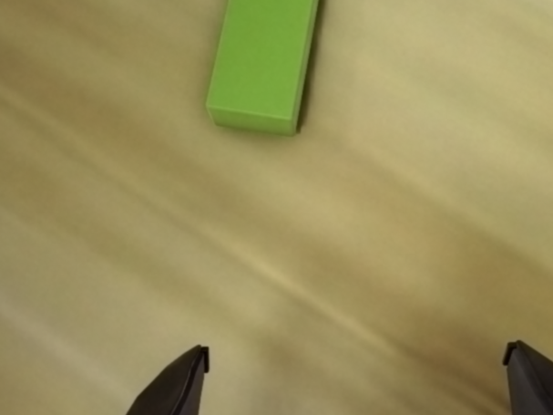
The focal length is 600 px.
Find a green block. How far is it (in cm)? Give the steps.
Position in the image: (269, 101)
Endpoints: (228, 0), (315, 15)
Span in the image = √((315 − 228)² + (15 − 0)²) = 88 px
Physical span ≈ 2.5 cm
Depth = focal length × physical span ÷ span in the image = 600 × 2.5 ÷ 88 = 17.0 cm
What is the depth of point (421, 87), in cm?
17.6
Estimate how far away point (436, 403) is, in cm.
15.4
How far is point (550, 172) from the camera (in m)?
0.171
